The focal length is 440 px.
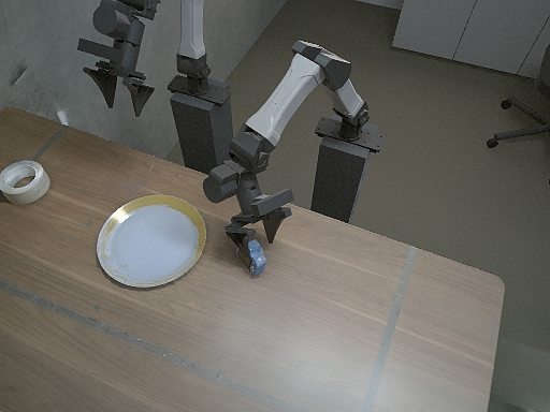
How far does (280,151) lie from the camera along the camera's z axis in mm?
2432

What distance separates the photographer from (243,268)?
3.436 feet

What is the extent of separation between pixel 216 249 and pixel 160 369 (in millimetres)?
300

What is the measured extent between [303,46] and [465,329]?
70.1 cm

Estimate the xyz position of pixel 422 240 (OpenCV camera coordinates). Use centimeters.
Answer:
(70.8, 16.7, 211.4)

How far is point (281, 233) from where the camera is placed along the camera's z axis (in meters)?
1.106

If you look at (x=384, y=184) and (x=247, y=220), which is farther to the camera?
(x=384, y=184)

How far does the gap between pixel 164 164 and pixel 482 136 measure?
78.67 inches

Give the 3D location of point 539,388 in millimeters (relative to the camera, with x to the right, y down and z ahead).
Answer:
(1039, 719, 1730)

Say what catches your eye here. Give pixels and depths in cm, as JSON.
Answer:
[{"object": "plate", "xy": [174, 239], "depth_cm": 108.7}]

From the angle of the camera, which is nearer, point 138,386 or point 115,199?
point 138,386

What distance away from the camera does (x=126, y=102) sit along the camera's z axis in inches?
75.05

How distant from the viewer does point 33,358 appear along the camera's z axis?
0.919 meters

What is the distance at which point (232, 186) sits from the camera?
2.983ft

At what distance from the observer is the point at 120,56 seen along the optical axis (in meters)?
0.912

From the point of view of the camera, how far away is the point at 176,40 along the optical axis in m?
2.107

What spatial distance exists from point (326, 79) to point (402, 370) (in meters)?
0.634

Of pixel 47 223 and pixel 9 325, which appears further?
pixel 47 223
